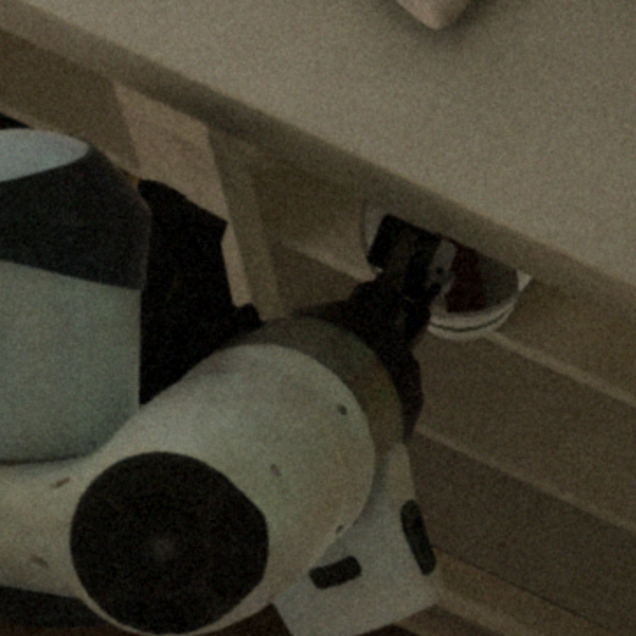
Calculate the distance from the surface at (206, 271) to the surface at (589, 631).
Roughly 0.89 m.
I need to know: is the surface at (389, 285) over 3 m from the camera? Reply YES or NO.
NO.
Okay, the surface at (206, 271) versus the surface at (628, 443): which one's closer to the camera?
The surface at (206, 271).
How far is the surface at (229, 315) away from the surface at (113, 271)?
Roughly 0.13 m.
